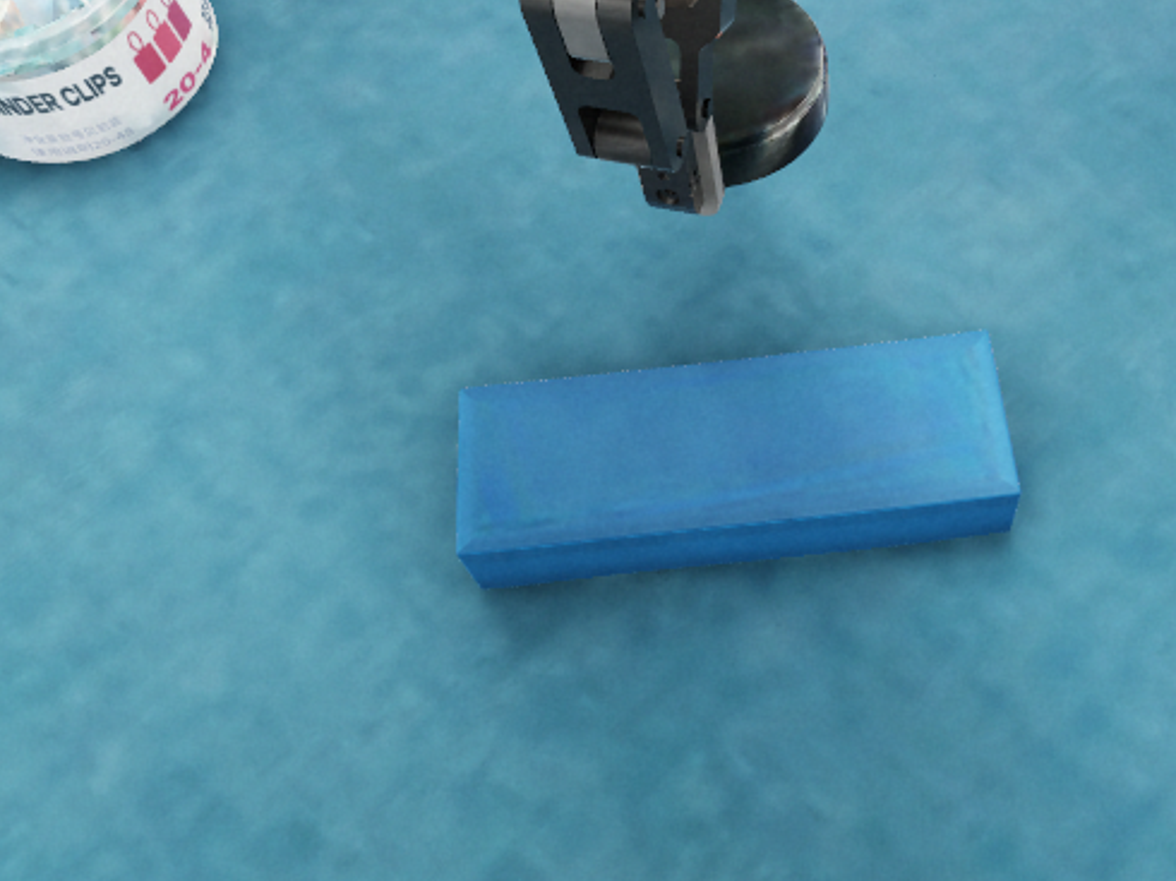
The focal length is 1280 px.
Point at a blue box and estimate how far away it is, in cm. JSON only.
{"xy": [824, 421], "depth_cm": 36.9}
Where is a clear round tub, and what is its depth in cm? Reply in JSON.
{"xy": [164, 49], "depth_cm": 46.7}
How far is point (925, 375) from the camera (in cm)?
37.4
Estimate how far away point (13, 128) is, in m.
0.462
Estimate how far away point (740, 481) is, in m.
0.363
